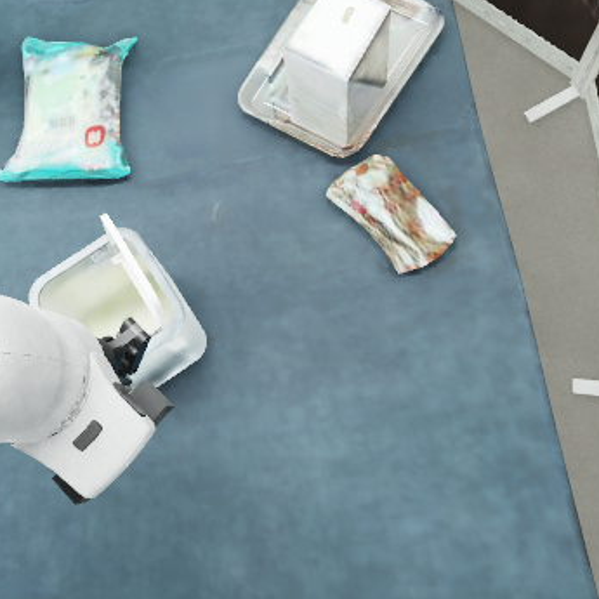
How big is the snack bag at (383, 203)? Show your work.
Physical size ≈ 15.3 cm
Edges: (350, 168), (434, 258)
Apparent size = √((434 − 350)² + (258 − 168)²) = 123 px
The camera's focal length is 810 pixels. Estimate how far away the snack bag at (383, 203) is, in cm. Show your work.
Distance = focal length × physical size ÷ apparent size = 810 × 15.3 ÷ 123 = 100.8 cm
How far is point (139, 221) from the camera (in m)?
1.06
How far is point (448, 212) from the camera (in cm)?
100.9
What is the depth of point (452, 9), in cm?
111.1
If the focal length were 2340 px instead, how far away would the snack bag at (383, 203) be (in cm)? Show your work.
Distance = focal length × physical size ÷ apparent size = 2340 × 15.3 ÷ 123 = 291.1 cm
